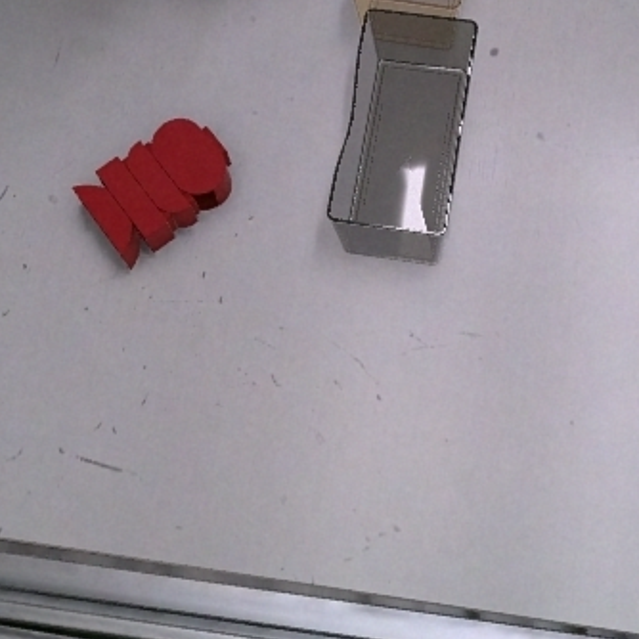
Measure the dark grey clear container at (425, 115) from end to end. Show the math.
Physical size ≈ 17.1 cm
Edge pixels: (381, 258), (419, 13)
Size in the image = √((419 - 381)² + (258 - 13)²) = 248 px
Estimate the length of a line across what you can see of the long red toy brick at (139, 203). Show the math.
Physical size ≈ 7.0 cm
Edge pixels: (108, 162), (168, 242)
Size in the image = √((168 - 108)² + (242 - 162)²) = 100 px
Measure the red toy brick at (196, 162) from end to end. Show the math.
Physical size ≈ 6.9 cm
Edge pixels: (166, 122), (225, 199)
Size in the image = √((225 - 166)² + (199 - 122)²) = 97 px
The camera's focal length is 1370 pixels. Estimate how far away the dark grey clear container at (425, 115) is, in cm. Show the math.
Distance from the camera = focal length · physical size / size in the image = 1370 · 17.1 / 248 = 94.5 cm
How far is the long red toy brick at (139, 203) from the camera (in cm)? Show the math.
Distance from the camera = focal length · physical size / size in the image = 1370 · 7.0 / 100 = 95.9 cm
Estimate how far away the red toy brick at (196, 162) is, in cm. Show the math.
Distance from the camera = focal length · physical size / size in the image = 1370 · 6.9 / 97 = 97.5 cm
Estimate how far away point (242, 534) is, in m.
0.885
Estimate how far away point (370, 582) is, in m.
0.867
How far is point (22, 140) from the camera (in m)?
1.014
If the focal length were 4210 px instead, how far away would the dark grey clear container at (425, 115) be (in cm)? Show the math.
Distance from the camera = focal length · physical size / size in the image = 4210 · 17.1 / 248 = 290.3 cm
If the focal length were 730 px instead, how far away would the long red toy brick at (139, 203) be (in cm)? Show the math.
Distance from the camera = focal length · physical size / size in the image = 730 · 7.0 / 100 = 51.1 cm
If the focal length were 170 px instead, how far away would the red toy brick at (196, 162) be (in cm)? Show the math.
Distance from the camera = focal length · physical size / size in the image = 170 · 6.9 / 97 = 12.1 cm
